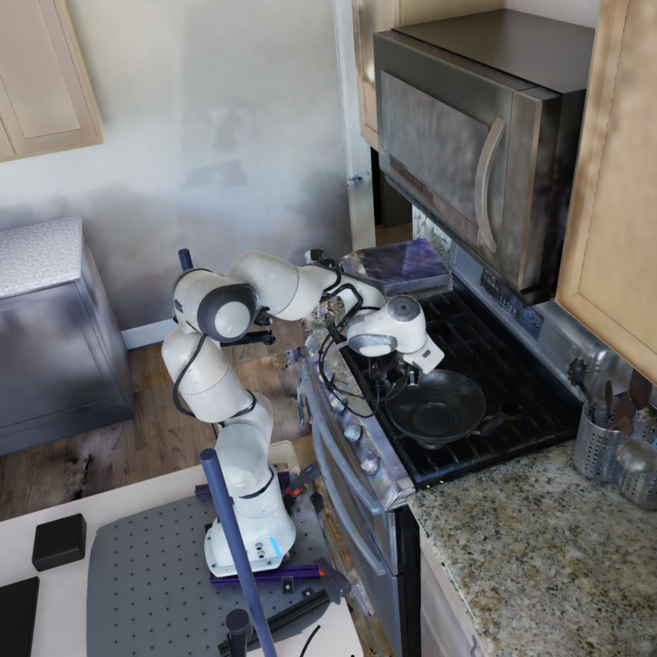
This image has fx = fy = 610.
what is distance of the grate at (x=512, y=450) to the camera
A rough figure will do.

That's 1.6 meters.

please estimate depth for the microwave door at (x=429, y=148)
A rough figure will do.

1.5 meters or so.

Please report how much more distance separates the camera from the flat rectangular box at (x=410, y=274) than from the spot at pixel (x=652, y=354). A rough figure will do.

Approximately 1.2 meters.

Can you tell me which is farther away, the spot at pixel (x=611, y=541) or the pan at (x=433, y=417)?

I think the pan at (x=433, y=417).

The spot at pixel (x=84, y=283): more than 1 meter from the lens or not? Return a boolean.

True

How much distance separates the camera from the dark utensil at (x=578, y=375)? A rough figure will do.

The depth is 1.5 meters.

